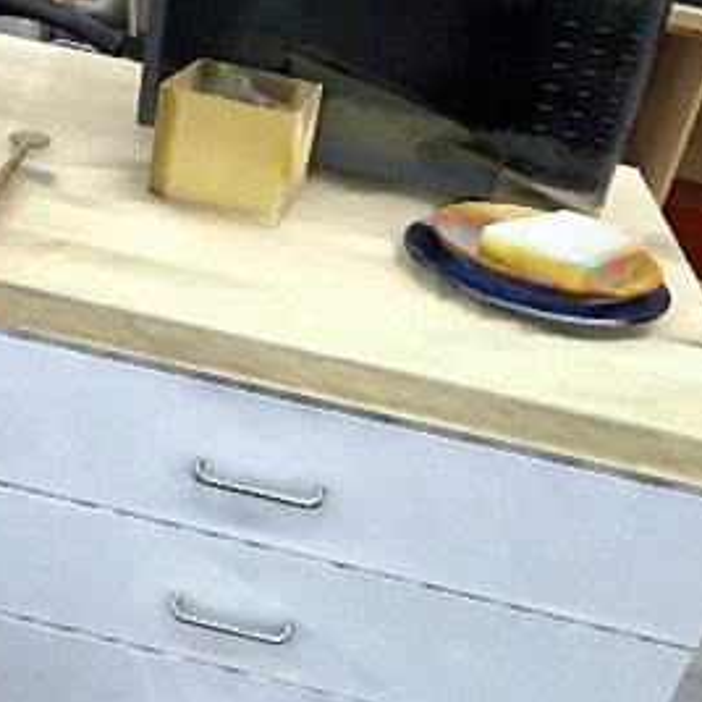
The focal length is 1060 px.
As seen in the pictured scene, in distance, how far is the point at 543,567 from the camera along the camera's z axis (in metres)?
0.860

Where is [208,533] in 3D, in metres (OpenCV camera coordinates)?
(-0.122, 0.155, 0.882)

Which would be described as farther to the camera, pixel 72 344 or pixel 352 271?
pixel 352 271

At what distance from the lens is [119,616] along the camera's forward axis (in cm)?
92.6

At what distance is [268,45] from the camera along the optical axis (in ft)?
3.683

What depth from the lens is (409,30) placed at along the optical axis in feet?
3.629

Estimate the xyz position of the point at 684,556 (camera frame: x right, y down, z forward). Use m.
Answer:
(0.259, 0.162, 0.844)

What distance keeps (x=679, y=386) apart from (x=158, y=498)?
0.436 meters

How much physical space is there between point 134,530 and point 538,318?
1.307 feet

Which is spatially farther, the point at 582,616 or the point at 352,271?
the point at 352,271

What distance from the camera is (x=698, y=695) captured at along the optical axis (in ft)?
6.268

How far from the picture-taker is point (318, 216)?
1081 mm

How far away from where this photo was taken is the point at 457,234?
1043 millimetres

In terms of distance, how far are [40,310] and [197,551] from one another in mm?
245

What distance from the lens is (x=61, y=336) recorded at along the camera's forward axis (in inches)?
31.89

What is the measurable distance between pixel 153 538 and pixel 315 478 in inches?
6.19

